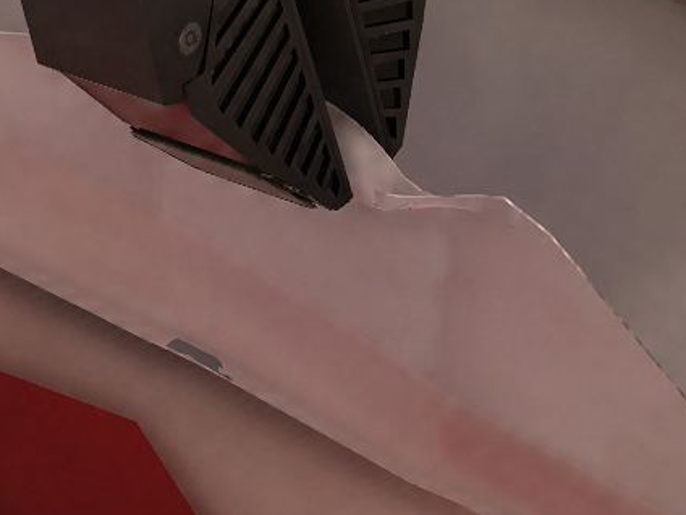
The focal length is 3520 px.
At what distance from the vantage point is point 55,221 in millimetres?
617

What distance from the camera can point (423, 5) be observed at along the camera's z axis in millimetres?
538

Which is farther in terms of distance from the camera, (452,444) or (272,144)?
(452,444)

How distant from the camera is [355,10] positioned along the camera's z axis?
0.525 metres

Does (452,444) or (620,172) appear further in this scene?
(620,172)

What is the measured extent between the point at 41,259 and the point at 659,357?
0.114 meters

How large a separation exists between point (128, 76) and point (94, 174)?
9.6 centimetres

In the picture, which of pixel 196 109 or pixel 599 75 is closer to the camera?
pixel 196 109

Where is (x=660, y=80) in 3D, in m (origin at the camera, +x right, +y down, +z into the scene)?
(0.061, -0.034, 0.671)

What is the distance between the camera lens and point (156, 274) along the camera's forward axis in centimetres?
61.5

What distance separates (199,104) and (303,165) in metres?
0.030

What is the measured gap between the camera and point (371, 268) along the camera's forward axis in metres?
0.564

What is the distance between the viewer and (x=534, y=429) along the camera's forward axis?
0.567 m

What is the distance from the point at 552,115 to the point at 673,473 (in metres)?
0.128

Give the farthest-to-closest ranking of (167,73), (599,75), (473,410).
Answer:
(599,75) → (473,410) → (167,73)

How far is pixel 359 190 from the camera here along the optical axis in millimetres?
535

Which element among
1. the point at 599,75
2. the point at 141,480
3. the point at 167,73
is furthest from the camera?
the point at 599,75

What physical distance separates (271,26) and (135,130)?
34mm

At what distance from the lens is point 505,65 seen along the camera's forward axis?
67.2 cm

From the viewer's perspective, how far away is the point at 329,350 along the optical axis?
0.595 meters

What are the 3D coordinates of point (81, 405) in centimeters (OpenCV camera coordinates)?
(-4.7, 2.7, 63.6)

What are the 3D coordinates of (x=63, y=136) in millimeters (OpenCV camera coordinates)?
(-47, -20, 588)

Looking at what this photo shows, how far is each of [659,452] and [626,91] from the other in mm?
133
